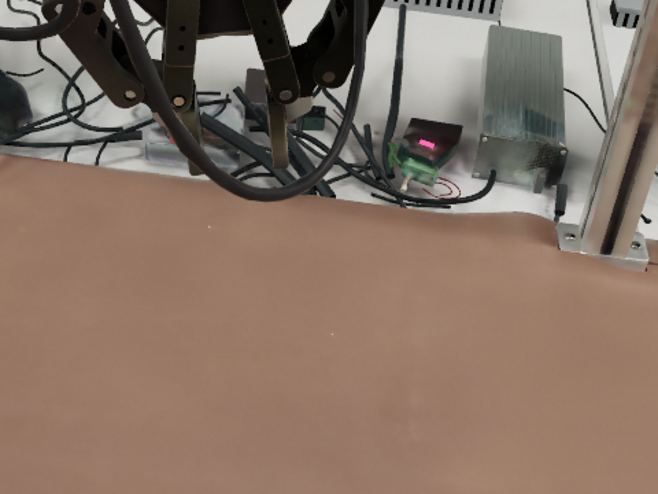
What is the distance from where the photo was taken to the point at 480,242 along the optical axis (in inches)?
41.48

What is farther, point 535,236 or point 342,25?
point 535,236

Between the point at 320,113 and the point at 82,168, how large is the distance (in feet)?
0.804

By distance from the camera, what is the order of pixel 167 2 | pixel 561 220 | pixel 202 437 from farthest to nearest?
pixel 561 220 → pixel 202 437 → pixel 167 2

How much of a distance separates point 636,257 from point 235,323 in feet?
1.189

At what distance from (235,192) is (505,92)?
0.843m

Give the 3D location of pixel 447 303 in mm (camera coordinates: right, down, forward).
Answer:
(97, 47, 992)

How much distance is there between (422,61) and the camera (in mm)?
1344

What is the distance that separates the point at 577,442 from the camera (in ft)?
2.903

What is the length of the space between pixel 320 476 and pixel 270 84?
40.5 cm

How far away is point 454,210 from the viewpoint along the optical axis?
1131 millimetres

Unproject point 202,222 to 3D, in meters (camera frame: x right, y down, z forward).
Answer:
(-0.109, -0.021, 1.042)

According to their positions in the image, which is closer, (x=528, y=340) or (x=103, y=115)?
(x=528, y=340)

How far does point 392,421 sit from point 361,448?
1.42 inches

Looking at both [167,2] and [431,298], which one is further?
[431,298]

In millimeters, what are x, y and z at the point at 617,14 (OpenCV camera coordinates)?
(340, -274, 1421)

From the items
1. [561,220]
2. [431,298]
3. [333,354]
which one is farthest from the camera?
[561,220]

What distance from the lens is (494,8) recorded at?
4.676 ft

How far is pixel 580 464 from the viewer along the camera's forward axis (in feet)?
2.849

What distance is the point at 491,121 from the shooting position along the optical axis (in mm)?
1166

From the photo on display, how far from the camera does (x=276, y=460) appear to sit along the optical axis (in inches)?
33.18

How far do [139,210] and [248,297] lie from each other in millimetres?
143

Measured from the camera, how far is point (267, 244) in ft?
3.373
